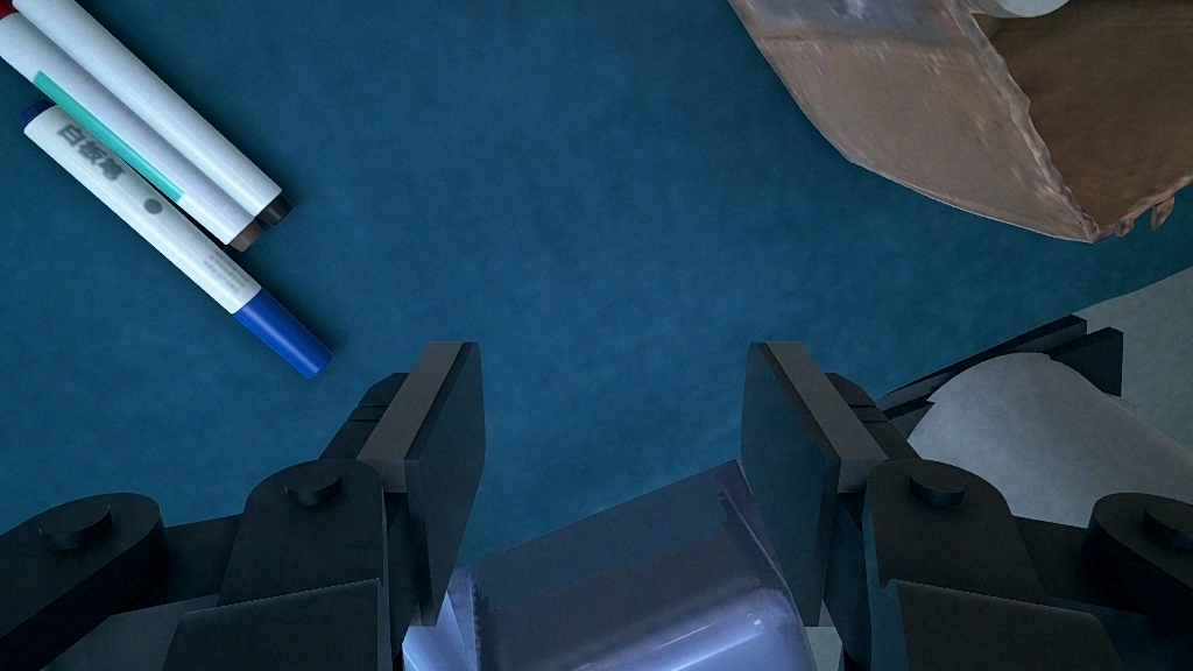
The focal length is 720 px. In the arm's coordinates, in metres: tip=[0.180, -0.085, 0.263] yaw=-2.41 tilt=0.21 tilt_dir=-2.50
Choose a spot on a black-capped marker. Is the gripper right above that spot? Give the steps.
Black-capped marker: pixel (48, 13)
Spot straight below the gripper: (493, 167)
Gap right in the image: about -0.153 m
Gap up in the image: about 0.061 m
Image right, in the arm's axes = (cos(yaw), sin(yaw)) = (cos(-2.41), sin(-2.41)) = (-0.744, -0.668)
Image up, in the arm's axes = (-sin(yaw), cos(yaw)) = (0.668, -0.744)
Move = gap right * image right + gap up * image up = -0.153 * (-0.744, -0.668) + 0.061 * (0.668, -0.744) = (0.155, 0.057) m
New position = tip + move = (0.180, -0.085) + (0.155, 0.057) = (0.335, -0.028) m
Distance to move = sqrt(0.155^2 + 0.057^2) = 0.165 m
Lined up (within 0.02 m)? 0.165 >= 0.02, so no
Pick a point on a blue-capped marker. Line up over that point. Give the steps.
Blue-capped marker: pixel (131, 206)
Spot straight below the gripper: (493, 167)
Gap right in the image: about -0.143 m
Gap up in the image: about -0.008 m
Image right, in the arm's axes = (cos(yaw), sin(yaw)) = (cos(-2.41), sin(-2.41)) = (-0.744, -0.668)
Image up, in the arm's axes = (-sin(yaw), cos(yaw)) = (0.668, -0.744)
Move = gap right * image right + gap up * image up = -0.143 * (-0.744, -0.668) + (-0.008) * (0.668, -0.744) = (0.101, 0.101) m
New position = tip + move = (0.180, -0.085) + (0.101, 0.101) = (0.281, 0.016) m
Distance to move = sqrt(0.101^2 + 0.101^2) = 0.143 m
Lined up already (within 0.02 m)? 0.143 >= 0.02, so no
